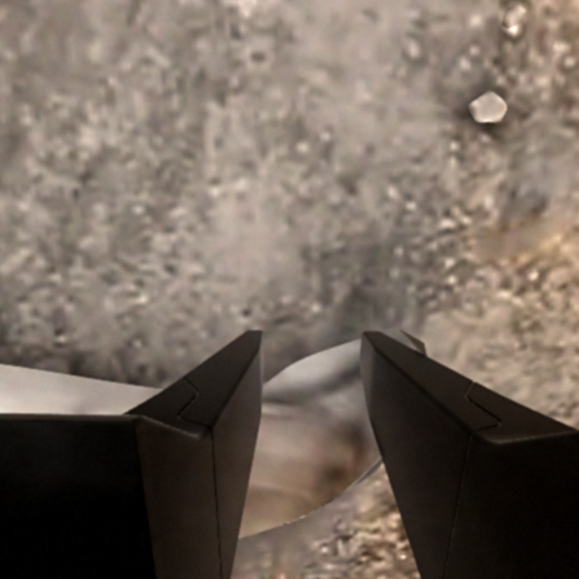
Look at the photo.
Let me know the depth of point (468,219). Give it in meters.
0.182 m
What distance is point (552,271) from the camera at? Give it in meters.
0.190 m
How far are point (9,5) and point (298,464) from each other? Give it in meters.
0.198 m
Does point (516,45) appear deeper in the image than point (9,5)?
yes
